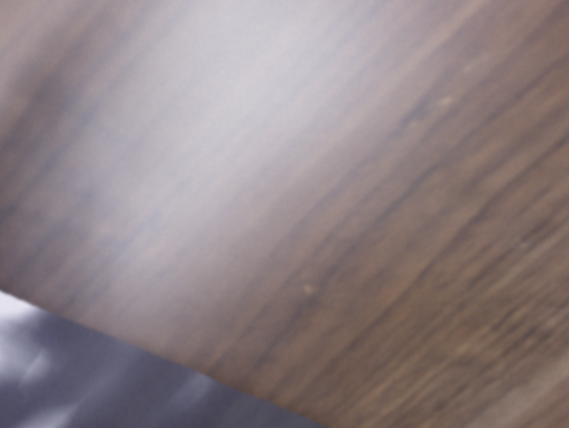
The distance from the camera to the surface at (96, 90) is 27.9 cm.
The real-world distance between the surface at (300, 90) and the surface at (231, 180) is approximately 3.3 cm.
Seen from the camera, the surface at (438, 157) lies at a depth of 28.8 cm.
The surface at (293, 297) appears at a camera distance of 30.8 cm.
Measured from the camera, the surface at (231, 180) is 29.1 cm away.
